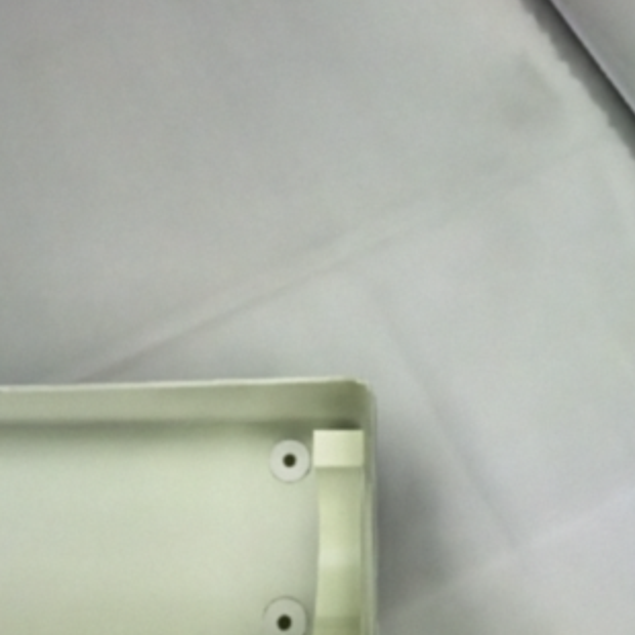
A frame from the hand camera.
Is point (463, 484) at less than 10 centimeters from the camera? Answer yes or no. No
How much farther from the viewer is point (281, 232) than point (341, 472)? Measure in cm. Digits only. 7
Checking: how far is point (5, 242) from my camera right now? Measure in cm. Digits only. 22
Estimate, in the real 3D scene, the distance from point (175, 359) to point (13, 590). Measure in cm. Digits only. 9
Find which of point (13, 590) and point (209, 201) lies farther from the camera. point (209, 201)
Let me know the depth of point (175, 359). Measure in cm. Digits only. 20
